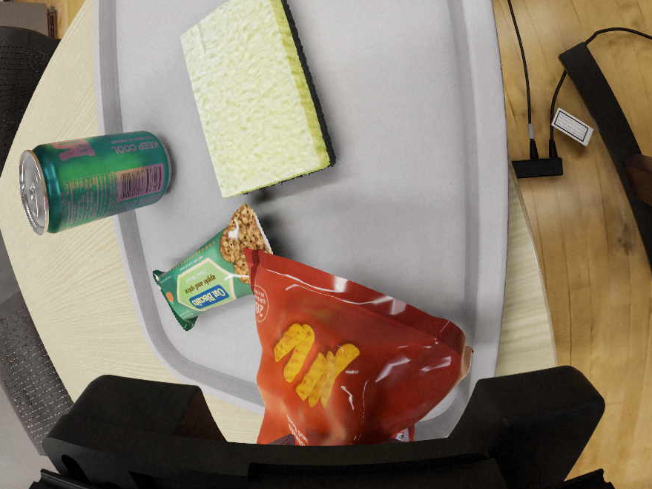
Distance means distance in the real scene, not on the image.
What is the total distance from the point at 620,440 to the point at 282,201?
50.48 inches

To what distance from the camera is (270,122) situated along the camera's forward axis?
0.18 metres

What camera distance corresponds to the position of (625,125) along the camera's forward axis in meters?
0.55

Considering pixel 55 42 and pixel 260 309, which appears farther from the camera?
pixel 55 42

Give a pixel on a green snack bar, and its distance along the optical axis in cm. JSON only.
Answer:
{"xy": [220, 274], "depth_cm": 22.4}

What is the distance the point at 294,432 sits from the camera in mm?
162

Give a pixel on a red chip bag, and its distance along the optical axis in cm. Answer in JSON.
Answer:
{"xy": [396, 356], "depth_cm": 12.3}

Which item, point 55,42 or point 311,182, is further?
point 55,42

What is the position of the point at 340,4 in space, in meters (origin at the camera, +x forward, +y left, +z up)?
(0.163, -0.008, 0.125)

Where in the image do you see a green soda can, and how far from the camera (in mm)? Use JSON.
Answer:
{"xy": [143, 176], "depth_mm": 225}

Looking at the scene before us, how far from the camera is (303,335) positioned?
0.15 metres

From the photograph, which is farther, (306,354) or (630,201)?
(630,201)

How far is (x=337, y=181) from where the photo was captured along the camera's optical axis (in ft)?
0.64

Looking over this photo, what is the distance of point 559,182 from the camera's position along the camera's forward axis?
72.6cm

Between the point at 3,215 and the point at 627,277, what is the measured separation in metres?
1.44

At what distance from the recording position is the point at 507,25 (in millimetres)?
669

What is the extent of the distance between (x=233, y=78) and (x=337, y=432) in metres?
0.18

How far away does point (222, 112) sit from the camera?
0.634 feet

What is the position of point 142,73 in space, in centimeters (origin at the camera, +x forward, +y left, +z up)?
(24.3, 14.5, 13.3)

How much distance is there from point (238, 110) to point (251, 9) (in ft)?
0.19
